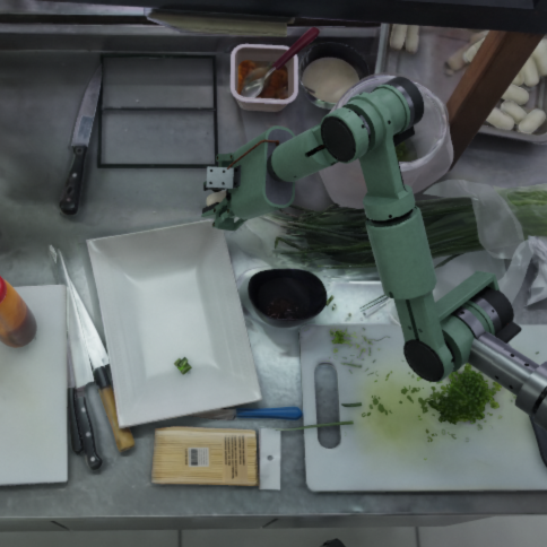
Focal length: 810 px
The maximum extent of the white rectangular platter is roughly 30 cm.
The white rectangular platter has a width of 21 cm.
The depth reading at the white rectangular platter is 126 cm.
